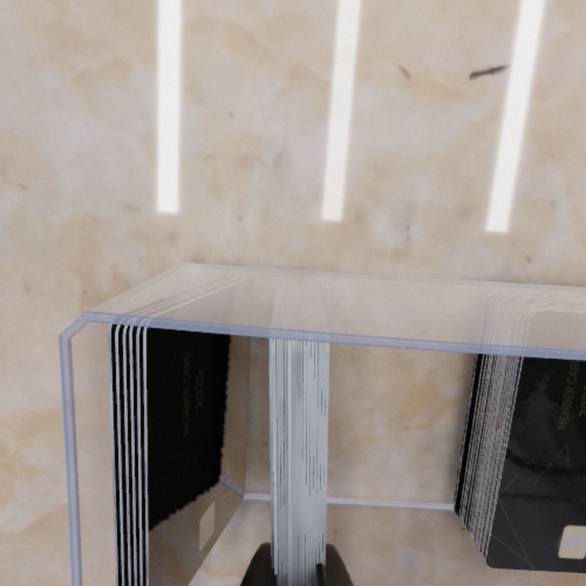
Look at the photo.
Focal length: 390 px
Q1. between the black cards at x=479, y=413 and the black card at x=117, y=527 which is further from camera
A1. the black cards

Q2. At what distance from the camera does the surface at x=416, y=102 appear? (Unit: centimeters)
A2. ~12.3 centimeters

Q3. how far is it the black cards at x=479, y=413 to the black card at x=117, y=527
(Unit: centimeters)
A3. ~11.3 centimeters

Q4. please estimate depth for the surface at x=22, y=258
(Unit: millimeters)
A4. ~136 millimeters

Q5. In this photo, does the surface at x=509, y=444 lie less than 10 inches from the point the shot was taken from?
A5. yes

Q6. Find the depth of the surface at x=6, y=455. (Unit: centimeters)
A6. ~15.5 centimeters

